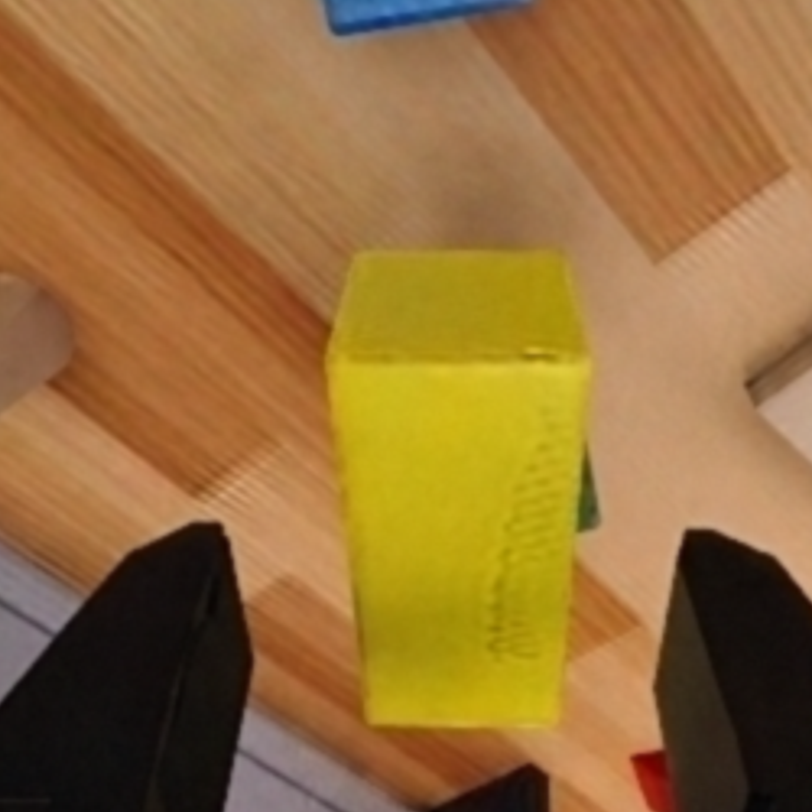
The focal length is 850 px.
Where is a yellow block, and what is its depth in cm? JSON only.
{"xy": [505, 404], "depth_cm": 9.1}
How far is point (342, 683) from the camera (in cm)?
24.5
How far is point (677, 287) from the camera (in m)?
0.174
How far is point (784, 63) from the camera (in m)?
0.150
